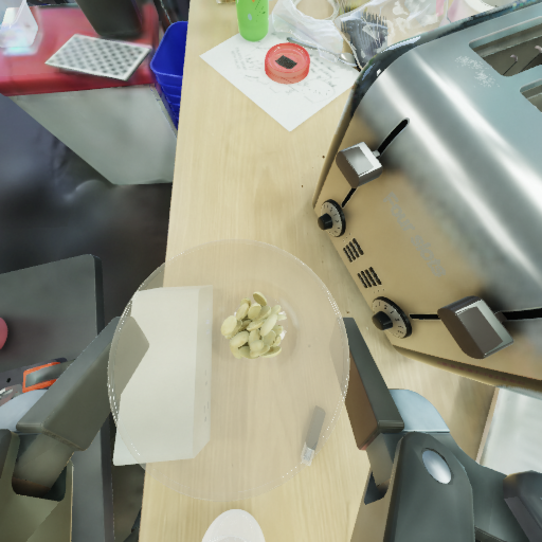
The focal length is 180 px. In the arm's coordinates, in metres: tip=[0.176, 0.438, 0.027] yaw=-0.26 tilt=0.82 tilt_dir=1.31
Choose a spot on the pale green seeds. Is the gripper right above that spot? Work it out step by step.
Pale green seeds: at (266, 327)
Going straight down, the gripper lands at: (251, 312)
Gap right in the image: about 0.011 m
Gap up in the image: about -0.011 m
Image right, in the arm's axes = (cos(yaw), sin(yaw)) = (cos(-0.26), sin(-0.26)) = (0.966, -0.257)
Image up, in the arm's axes = (-sin(yaw), cos(yaw)) = (0.257, 0.966)
Move = gap right * image right + gap up * image up = 0.011 * (0.966, -0.257) + (-0.011) * (0.257, 0.966) = (0.008, -0.013) m
Target = tip + move = (0.176, 0.438) + (0.008, -0.013) = (0.184, 0.425) m
Length of the move = sqrt(0.008^2 + (-0.013)^2) = 0.015 m
Lined up (within 0.02 m)? 0.015 < 0.02, so yes
